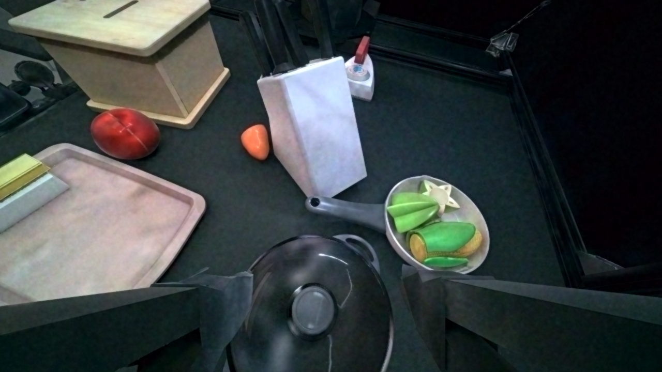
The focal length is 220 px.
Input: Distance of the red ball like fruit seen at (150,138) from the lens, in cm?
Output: Looks like 26.0 centimeters.
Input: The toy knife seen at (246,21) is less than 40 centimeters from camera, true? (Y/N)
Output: Y
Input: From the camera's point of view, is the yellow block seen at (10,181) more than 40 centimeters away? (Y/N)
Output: N
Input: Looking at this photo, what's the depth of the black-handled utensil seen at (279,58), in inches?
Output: Maybe 7.3 inches.
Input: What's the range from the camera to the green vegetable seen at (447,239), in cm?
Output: Estimated at 21.3 centimeters.
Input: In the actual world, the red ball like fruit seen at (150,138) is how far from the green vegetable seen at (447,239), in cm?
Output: About 35.2 centimeters, straight-line.
